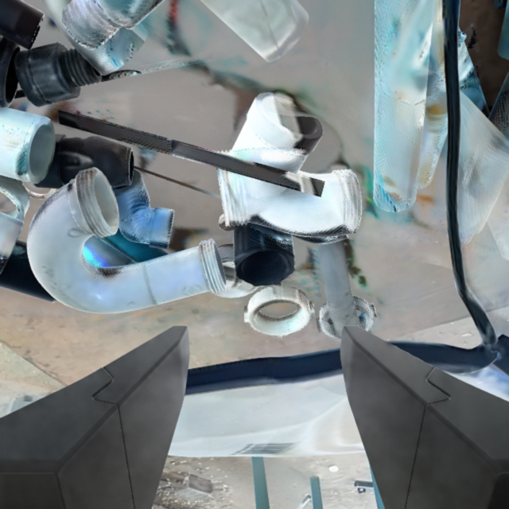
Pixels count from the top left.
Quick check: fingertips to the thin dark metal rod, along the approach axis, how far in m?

~0.178 m

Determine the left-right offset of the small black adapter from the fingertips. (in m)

Left 0.115 m

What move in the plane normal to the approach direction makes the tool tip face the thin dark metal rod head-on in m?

Left 0.051 m, then up 0.005 m

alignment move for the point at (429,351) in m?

Right 0.064 m, then down 0.037 m

